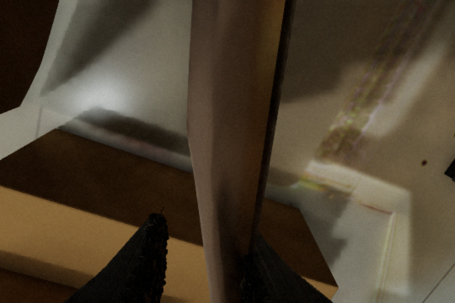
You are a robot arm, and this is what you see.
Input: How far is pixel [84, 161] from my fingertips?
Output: 0.250 metres
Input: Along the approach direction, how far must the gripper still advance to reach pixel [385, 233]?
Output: 0.215 metres
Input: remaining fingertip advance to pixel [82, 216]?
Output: 0.114 metres
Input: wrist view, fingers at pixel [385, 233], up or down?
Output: Down
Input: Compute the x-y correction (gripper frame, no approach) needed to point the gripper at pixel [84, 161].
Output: Left by 0.122 metres, then down by 0.095 metres
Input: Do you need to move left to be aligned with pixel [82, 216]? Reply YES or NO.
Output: YES
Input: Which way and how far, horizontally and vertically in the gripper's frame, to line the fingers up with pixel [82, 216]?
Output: Left by 0.098 metres, then down by 0.098 metres
